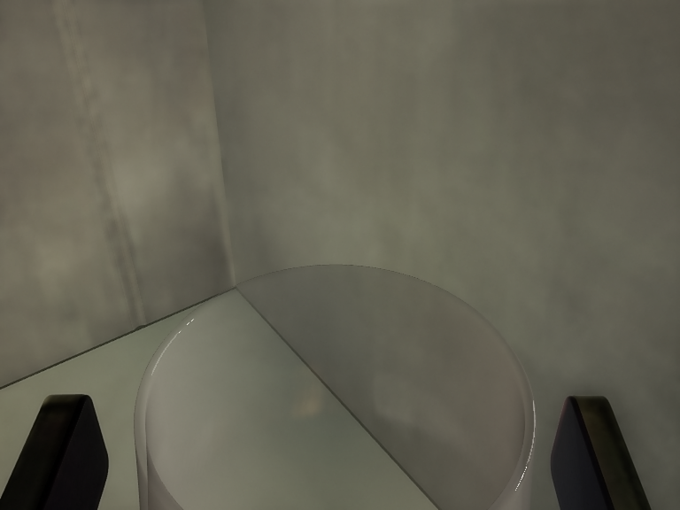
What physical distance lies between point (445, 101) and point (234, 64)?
105mm

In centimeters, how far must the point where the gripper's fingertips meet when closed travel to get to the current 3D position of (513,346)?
5.2

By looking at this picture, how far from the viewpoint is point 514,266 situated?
0.522 feet

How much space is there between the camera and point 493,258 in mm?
164

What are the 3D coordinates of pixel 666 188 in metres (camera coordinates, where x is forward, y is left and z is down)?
(0.120, -0.055, -0.011)

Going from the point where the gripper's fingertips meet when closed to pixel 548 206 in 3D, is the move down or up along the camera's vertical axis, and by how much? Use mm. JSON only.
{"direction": "up", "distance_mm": 33}

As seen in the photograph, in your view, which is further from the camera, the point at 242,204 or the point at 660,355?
the point at 242,204

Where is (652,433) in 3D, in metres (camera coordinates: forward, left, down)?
(0.143, -0.063, 0.036)

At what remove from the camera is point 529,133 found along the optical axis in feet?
0.462

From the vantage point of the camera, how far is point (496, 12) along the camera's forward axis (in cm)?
13.7

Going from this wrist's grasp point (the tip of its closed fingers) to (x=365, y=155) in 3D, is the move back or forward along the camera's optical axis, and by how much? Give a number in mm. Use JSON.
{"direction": "forward", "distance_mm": 51}

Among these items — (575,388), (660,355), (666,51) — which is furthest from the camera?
(575,388)

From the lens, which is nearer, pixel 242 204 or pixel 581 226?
pixel 581 226

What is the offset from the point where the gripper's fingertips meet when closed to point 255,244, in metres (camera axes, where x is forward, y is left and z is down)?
(0.141, 0.031, -0.028)

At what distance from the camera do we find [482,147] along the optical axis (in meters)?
0.153

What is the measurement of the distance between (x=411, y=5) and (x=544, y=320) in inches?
2.97

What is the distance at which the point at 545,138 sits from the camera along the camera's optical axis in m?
0.138

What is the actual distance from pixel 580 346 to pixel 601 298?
0.015m

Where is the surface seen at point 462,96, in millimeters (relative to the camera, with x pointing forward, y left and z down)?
(153, -26, -34)

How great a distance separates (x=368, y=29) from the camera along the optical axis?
0.171 meters

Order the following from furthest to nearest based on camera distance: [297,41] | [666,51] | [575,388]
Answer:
1. [297,41]
2. [575,388]
3. [666,51]

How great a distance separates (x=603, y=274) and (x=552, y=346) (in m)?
0.027

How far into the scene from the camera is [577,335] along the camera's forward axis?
0.150 metres

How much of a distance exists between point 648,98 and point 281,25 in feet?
0.388

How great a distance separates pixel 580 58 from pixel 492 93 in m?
0.023

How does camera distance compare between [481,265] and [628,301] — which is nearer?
[628,301]

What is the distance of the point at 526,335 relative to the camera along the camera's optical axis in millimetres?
164
